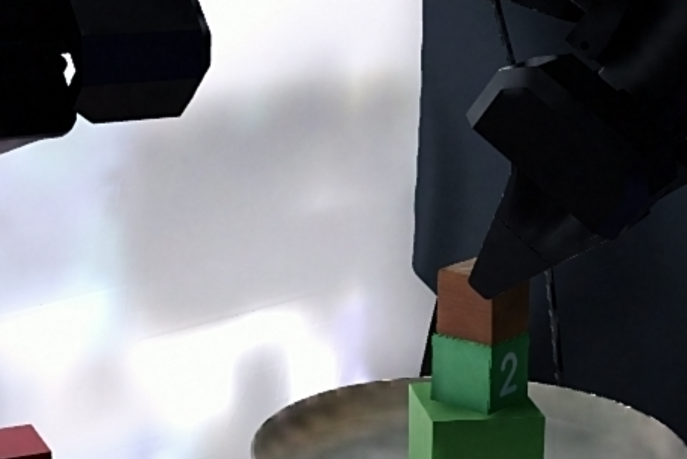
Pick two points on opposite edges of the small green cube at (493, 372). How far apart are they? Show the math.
Real size ~ 4.2 cm
Edges: (431, 371), (527, 373)
Apparent size = sqrt((527 - 431)**2 + (373 - 371)**2) = 96 px
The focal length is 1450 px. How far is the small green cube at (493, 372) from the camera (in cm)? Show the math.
Distance = focal length * real size / apparent size = 1450 * 4.2 / 96 = 63.4 cm
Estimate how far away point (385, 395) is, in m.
0.741
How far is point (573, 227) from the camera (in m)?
0.504
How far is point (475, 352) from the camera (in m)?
0.617
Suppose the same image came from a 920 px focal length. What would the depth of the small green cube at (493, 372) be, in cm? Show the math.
Distance = focal length * real size / apparent size = 920 * 4.2 / 96 = 40.2 cm
